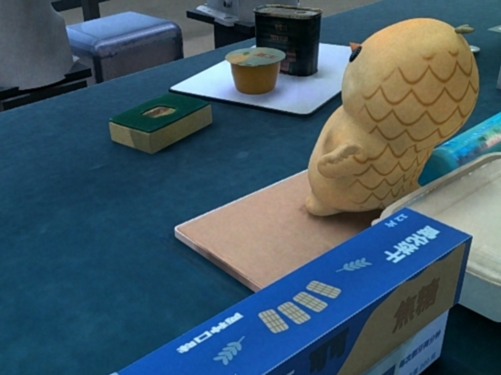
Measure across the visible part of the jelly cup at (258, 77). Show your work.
Physical size ≈ 6.0 cm
Edge pixels: (233, 79), (277, 77)
Size in the image = sqrt((277 - 233)^2 + (79 - 77)^2) = 44 px
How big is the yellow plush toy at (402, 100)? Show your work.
Physical size ≈ 16.2 cm
Edge pixels: (365, 211), (430, 19)
Size in the image = sqrt((430 - 365)^2 + (211 - 19)^2) = 203 px
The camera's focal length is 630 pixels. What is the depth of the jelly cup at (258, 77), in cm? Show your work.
Distance = focal length * physical size / size in the image = 630 * 6.0 / 44 = 85.9 cm
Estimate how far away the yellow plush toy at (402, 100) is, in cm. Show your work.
Distance = focal length * physical size / size in the image = 630 * 16.2 / 203 = 50.3 cm
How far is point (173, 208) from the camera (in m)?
0.617
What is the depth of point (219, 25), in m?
1.223
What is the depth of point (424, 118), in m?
0.465
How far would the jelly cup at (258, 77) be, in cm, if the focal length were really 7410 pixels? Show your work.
Distance = focal length * physical size / size in the image = 7410 * 6.0 / 44 = 1010.5 cm
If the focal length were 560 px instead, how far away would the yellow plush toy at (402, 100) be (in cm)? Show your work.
Distance = focal length * physical size / size in the image = 560 * 16.2 / 203 = 44.7 cm
